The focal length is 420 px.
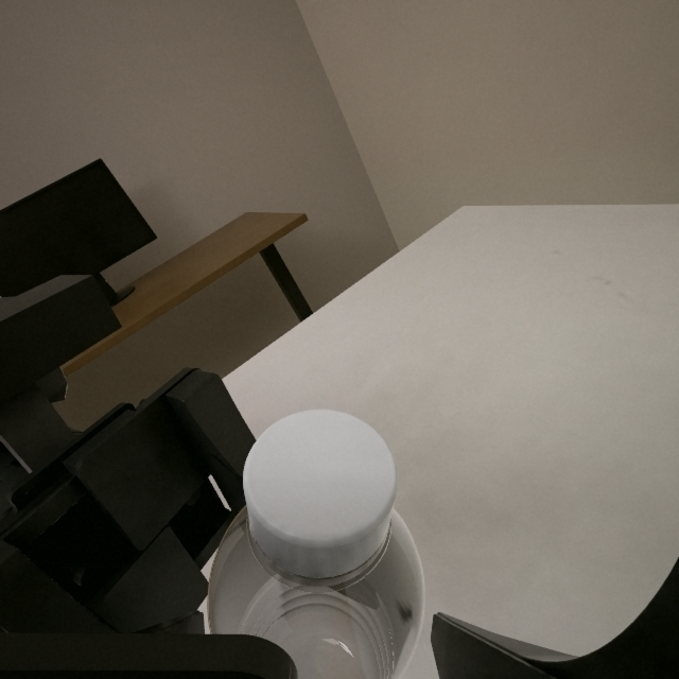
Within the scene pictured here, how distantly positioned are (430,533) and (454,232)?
0.58 meters

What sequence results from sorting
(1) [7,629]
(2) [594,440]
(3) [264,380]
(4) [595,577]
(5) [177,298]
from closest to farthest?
(1) [7,629] < (4) [595,577] < (2) [594,440] < (3) [264,380] < (5) [177,298]

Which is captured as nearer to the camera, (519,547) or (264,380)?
(519,547)

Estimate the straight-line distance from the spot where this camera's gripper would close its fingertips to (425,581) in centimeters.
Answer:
20.2

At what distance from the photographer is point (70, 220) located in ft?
5.36

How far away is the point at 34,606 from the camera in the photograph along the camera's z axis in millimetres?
123

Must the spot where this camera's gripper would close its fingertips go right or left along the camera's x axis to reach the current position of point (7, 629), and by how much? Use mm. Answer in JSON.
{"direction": "left", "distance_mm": 86}

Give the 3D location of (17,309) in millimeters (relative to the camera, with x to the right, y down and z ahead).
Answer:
(-118, -11, 156)

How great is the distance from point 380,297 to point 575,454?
0.42 metres

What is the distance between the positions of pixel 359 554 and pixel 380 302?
2.053 feet

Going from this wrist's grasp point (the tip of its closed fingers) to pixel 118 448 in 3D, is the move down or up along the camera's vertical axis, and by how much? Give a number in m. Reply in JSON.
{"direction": "up", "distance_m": 0.053}

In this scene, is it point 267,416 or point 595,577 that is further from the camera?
point 267,416

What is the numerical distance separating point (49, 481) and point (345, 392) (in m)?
0.40

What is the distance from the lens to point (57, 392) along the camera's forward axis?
21.7 cm

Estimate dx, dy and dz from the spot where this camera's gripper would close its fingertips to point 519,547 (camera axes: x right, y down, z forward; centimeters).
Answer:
(13.4, 5.4, 16.0)

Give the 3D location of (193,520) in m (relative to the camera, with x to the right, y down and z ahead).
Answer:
(-0.075, 0.093, 0.217)

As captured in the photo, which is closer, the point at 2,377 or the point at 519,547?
the point at 2,377

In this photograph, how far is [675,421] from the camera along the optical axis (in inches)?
12.66

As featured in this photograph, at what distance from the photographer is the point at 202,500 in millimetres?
221

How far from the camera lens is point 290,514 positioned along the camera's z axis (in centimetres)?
7.2

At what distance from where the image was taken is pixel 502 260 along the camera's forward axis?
2.054 feet

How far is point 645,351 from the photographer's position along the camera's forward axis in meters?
0.38

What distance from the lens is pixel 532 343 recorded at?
0.46m

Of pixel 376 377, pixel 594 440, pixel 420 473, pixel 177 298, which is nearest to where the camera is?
pixel 594 440

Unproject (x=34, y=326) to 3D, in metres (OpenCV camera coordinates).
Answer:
(-0.113, -0.005, 0.157)

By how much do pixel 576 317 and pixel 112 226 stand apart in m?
1.76

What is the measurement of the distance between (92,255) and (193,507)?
1.79 m
